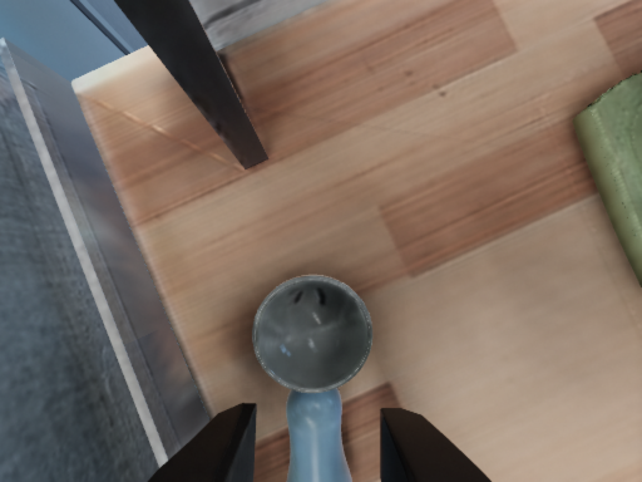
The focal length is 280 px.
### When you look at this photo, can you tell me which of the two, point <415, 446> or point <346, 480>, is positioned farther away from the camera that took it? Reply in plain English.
It's point <346, 480>.

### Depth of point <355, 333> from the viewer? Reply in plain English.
9 cm.

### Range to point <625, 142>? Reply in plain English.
About 9 cm from the camera.

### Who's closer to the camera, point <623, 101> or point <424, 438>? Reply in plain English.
Point <424, 438> is closest.

